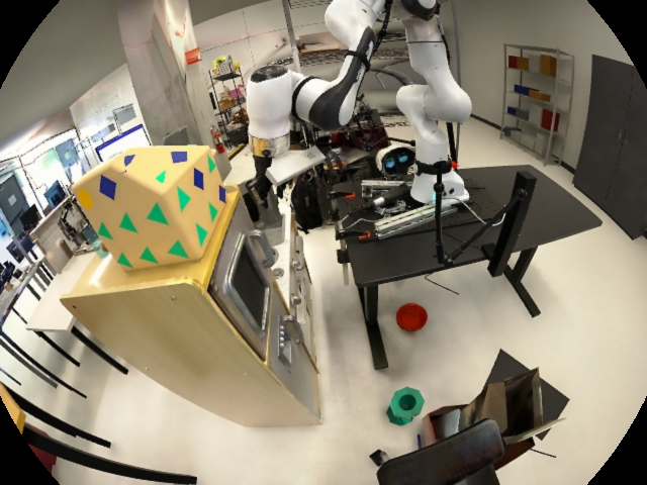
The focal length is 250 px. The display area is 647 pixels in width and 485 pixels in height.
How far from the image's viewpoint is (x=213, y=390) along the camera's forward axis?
526 millimetres

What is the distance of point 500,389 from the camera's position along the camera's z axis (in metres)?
0.459

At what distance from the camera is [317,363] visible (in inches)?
46.01

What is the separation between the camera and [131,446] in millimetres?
756

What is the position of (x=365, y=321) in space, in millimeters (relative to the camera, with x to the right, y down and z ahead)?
(228, 432, 1283)

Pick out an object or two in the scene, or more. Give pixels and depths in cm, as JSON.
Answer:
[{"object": "colored toy block", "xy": [161, 197], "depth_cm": 25.2}, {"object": "green spool", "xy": [403, 399], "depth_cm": 81.9}, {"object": "round red dish", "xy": [420, 315], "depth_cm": 126.3}]

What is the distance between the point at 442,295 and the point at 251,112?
4.587 ft

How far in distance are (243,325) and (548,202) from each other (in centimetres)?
124.5

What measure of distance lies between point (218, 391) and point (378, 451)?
71.2cm

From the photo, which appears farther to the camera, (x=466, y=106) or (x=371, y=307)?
(x=371, y=307)

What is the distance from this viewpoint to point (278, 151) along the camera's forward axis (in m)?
0.474

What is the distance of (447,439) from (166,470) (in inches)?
54.68

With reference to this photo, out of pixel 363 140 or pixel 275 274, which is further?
pixel 363 140

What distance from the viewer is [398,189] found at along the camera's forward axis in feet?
2.814

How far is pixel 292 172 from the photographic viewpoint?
1.528 ft

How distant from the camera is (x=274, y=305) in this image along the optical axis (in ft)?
2.073

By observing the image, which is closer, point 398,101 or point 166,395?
point 398,101

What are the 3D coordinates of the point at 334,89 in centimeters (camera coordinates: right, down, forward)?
(1.9, -28.0, 39.2)
